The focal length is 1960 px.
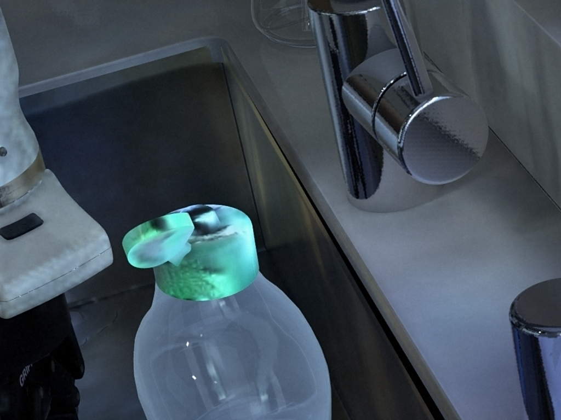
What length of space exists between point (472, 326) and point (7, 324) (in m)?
0.240

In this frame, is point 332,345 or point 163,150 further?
point 163,150

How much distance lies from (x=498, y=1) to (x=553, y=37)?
3.04 inches

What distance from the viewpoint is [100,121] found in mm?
1257

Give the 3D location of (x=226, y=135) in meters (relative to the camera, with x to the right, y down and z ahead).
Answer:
(-0.035, -0.049, 1.282)

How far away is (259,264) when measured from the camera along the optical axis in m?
1.309

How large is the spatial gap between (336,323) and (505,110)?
0.503ft

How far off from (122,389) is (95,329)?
0.076m

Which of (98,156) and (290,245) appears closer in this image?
(290,245)

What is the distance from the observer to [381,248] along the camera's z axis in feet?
3.153

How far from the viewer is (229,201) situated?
4.272 feet

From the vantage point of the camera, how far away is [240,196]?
130.3cm

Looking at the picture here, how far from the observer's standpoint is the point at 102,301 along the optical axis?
4.285 ft

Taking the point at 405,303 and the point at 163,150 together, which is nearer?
the point at 405,303

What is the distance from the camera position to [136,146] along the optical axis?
1.270 meters

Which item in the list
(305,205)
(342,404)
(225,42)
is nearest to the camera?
(305,205)

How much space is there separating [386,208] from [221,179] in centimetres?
31.8

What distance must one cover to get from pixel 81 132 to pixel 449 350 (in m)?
0.454

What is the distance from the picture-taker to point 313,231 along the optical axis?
1.051 meters

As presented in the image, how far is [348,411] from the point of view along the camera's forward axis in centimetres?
112.5

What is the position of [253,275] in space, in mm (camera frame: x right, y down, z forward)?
(-7, 18, 528)

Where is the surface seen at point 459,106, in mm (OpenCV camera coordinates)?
(82, -47, 896)

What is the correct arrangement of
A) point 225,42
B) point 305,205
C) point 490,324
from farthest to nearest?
point 225,42
point 305,205
point 490,324
